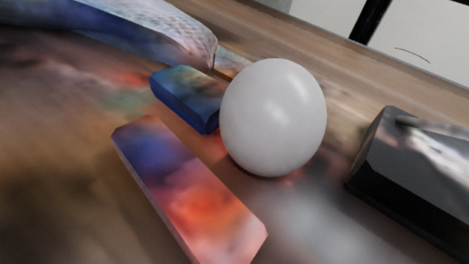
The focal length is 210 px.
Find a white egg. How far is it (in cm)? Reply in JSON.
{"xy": [254, 103], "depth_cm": 7.3}
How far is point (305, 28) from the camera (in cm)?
28.2
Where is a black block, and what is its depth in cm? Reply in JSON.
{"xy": [401, 174], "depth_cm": 8.6}
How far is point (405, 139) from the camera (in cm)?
10.6
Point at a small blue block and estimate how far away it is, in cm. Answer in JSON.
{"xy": [184, 96], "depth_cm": 10.3}
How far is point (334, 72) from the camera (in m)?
0.196
